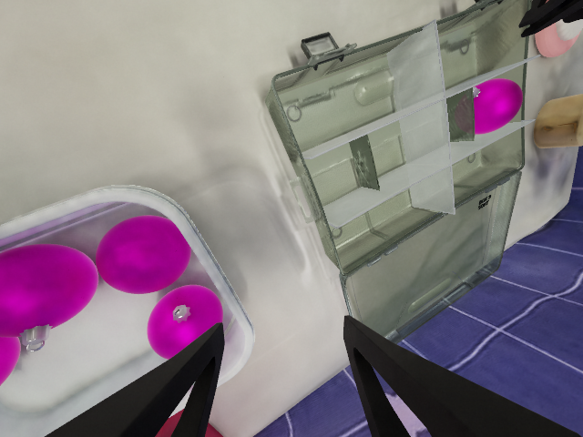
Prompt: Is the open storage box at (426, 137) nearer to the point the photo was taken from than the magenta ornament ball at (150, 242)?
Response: No.

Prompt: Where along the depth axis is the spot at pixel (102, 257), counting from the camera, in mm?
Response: 128

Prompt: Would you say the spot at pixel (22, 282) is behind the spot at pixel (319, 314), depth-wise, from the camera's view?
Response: No.

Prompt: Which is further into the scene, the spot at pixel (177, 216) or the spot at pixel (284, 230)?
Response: spot at pixel (284, 230)

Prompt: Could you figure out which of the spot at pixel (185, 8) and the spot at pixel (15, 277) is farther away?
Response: spot at pixel (185, 8)

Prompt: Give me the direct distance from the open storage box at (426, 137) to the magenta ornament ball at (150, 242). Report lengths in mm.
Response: 273

